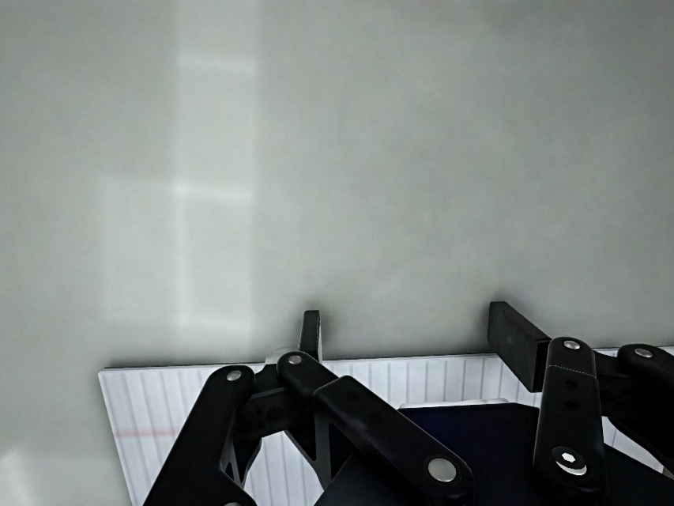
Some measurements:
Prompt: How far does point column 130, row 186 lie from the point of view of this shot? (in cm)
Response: 14.2

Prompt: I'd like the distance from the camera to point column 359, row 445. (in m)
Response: 0.077

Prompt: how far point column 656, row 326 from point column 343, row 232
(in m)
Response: 0.155

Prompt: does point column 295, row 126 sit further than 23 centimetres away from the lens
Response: no

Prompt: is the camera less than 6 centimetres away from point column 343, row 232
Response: no

